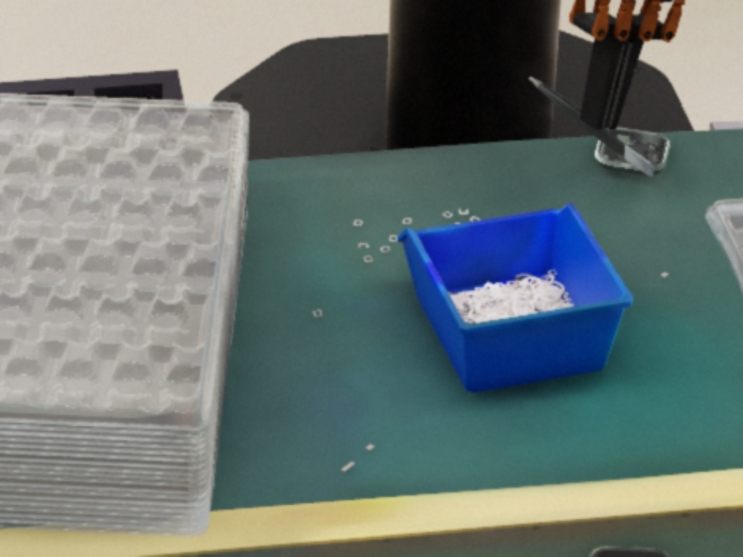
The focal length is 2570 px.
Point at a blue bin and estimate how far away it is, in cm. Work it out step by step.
Pixel: (492, 363)
Opposite edges: (426, 313), (621, 279)
Size in pixels = sqrt((621 - 426)^2 + (313 - 279)^2) = 198 px
True size: about 13.3 cm
Depth = focal length * true size / size in pixels = 2570 * 13.3 / 198 = 172.6 cm
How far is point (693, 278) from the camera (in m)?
1.745
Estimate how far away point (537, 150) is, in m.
1.876
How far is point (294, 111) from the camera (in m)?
2.537
